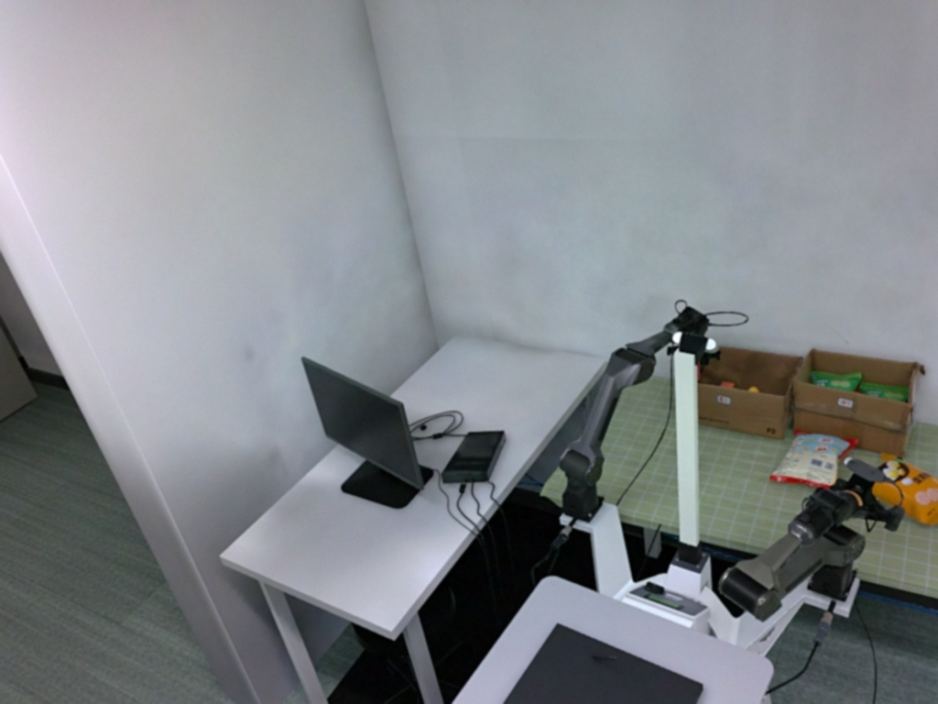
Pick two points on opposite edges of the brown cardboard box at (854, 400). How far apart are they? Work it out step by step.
Physical size ≈ 23.4 cm
Edge pixels: (848, 438), (862, 355)
Size in pixels = √((862 − 848)² + (438 − 355)²) = 84 px
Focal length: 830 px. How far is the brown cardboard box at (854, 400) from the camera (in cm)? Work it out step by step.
Distance = focal length × physical size ÷ size in pixels = 830 × 23.4 ÷ 84 = 231.2 cm
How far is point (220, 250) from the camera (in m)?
2.169
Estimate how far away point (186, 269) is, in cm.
208.9
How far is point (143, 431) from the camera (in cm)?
206.1
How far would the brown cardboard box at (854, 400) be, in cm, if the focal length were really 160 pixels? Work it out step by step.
Distance = focal length × physical size ÷ size in pixels = 160 × 23.4 ÷ 84 = 44.6 cm
